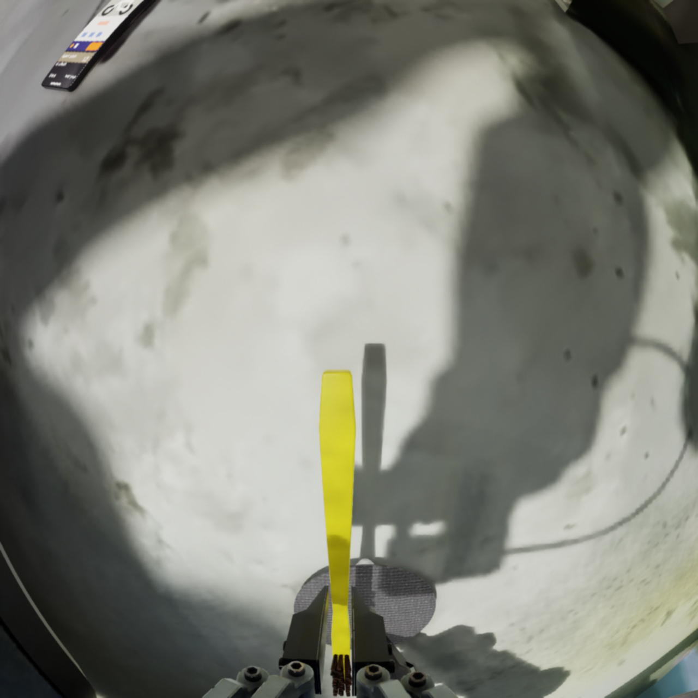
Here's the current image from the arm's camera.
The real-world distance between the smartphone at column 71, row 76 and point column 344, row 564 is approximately 41.0 centimeters.
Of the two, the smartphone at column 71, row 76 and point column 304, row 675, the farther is the smartphone at column 71, row 76.
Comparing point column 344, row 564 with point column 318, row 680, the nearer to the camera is point column 318, row 680.
